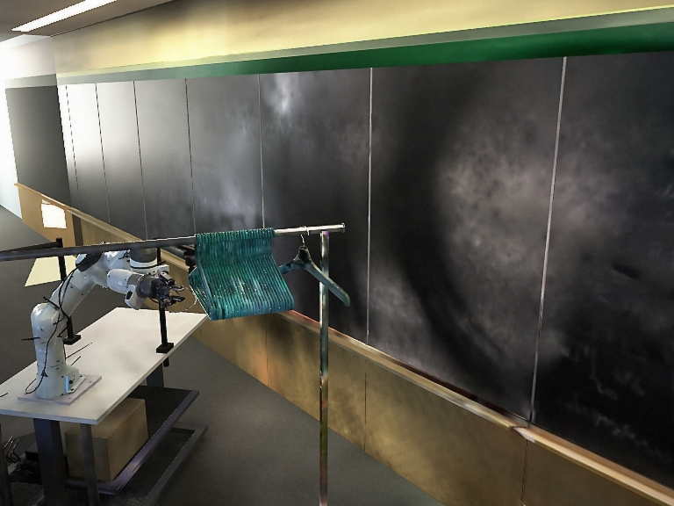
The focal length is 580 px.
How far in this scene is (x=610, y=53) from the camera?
2.013 m

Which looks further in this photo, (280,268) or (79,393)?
(79,393)

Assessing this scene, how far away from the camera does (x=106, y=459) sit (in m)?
2.629

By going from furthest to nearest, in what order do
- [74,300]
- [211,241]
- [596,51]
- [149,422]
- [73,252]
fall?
1. [149,422]
2. [74,300]
3. [596,51]
4. [211,241]
5. [73,252]

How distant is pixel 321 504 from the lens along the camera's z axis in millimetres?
2316

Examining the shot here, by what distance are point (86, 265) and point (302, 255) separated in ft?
3.286

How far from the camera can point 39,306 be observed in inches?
102.35

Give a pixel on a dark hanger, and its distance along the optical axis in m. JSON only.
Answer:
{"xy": [304, 260], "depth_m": 2.015}

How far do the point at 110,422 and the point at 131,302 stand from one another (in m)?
0.965

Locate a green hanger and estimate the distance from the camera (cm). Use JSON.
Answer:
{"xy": [190, 281], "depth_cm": 209.9}

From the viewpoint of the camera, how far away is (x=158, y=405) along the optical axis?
10.857 feet

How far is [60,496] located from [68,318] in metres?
0.830

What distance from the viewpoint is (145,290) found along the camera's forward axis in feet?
6.750

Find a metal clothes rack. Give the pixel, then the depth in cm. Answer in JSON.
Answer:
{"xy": [324, 351], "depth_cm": 214.0}

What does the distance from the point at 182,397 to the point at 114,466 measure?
74.3 centimetres

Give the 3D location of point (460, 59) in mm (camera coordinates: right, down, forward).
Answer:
(527, -828, 2495)

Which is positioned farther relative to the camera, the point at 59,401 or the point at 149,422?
the point at 149,422

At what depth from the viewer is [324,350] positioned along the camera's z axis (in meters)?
2.138

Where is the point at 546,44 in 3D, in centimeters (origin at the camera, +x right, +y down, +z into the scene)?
(78.4, -78.1, 218.6)

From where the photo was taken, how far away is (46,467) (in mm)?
2584
